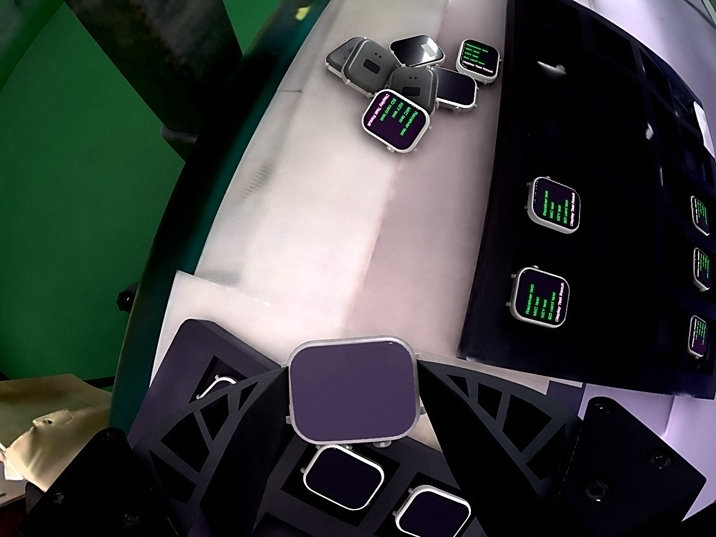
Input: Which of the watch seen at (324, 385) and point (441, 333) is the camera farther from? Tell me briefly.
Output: The farther one is point (441, 333).
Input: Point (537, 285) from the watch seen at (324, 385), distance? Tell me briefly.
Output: Roughly 17 cm in a straight line.
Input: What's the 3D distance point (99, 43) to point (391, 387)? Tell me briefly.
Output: It's about 38 cm.
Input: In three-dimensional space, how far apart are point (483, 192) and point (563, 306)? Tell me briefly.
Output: It comes to 10 cm.
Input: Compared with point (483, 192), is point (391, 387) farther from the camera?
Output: No.
